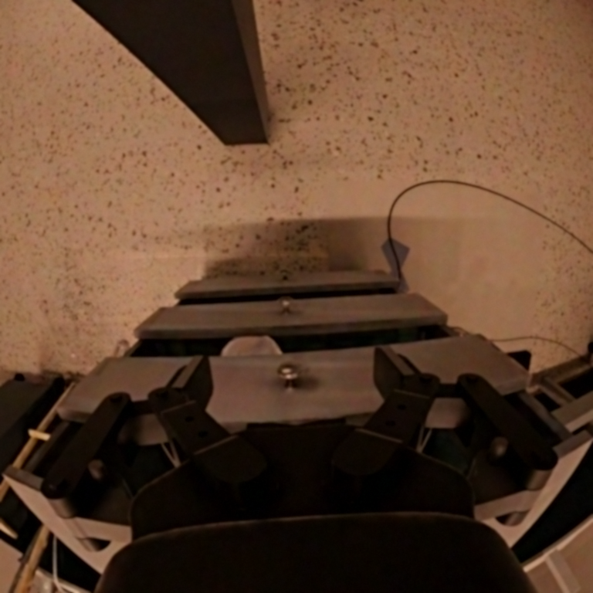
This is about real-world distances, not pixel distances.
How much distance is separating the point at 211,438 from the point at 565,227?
64.00 inches

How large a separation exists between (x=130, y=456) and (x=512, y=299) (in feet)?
4.551

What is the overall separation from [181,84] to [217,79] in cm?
6.0

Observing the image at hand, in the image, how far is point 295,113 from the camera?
806 millimetres

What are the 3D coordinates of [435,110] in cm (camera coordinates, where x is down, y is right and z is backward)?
(-66.4, 49.5, -80.5)

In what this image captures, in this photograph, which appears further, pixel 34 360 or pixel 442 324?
pixel 34 360

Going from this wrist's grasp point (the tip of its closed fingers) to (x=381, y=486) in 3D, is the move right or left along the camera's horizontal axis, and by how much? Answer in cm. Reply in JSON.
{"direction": "right", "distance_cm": 2.1}

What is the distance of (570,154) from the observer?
83.2 centimetres

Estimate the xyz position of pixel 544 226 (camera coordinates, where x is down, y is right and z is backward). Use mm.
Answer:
(-314, 1115, -939)

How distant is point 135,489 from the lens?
0.991ft

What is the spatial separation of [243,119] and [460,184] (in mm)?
787

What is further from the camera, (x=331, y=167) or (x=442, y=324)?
(x=331, y=167)

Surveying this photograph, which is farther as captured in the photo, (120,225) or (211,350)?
(120,225)

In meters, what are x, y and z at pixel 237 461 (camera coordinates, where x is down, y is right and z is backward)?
(0.036, -0.013, -0.055)

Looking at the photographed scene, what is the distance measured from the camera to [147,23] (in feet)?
0.578

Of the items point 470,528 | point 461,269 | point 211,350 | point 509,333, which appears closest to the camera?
point 470,528

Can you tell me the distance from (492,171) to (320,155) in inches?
26.82

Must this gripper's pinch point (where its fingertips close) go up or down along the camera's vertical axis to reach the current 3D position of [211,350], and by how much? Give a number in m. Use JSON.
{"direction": "down", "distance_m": 0.082}

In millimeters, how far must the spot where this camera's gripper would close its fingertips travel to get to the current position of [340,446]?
92

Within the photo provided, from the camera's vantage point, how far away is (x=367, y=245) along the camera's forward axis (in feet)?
3.099

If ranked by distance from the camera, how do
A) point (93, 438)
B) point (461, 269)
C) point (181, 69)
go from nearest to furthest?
point (93, 438) < point (181, 69) < point (461, 269)

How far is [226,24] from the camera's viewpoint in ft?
0.684

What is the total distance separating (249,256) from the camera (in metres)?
0.940

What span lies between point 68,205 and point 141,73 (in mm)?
569

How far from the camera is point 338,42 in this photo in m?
0.725

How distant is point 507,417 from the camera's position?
2.67 inches

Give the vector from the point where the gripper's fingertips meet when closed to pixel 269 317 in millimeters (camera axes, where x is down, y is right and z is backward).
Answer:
(0, -44, -346)
